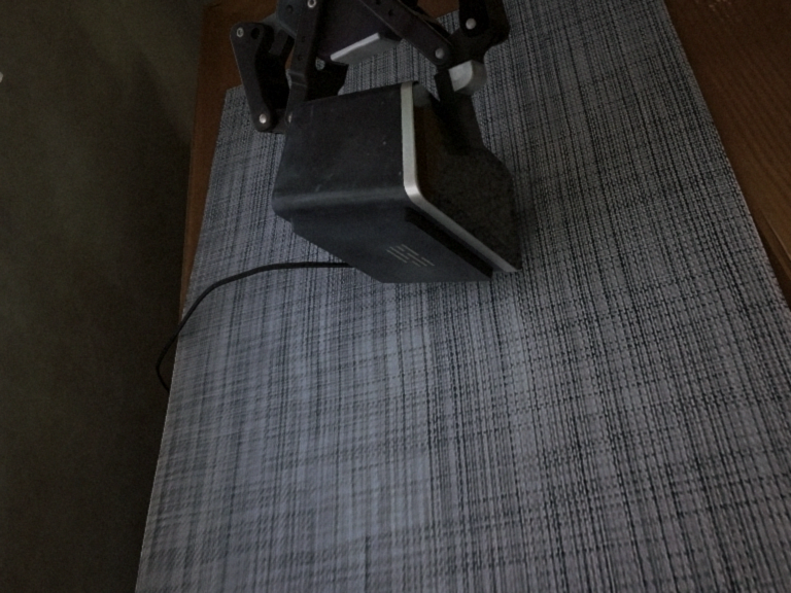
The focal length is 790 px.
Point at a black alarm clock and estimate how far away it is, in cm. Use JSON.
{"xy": [391, 158], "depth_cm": 33.4}
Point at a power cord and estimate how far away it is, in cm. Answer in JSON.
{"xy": [175, 333], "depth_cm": 48.8}
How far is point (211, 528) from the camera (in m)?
0.402
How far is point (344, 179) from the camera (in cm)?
34.6
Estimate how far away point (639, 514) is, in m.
0.328
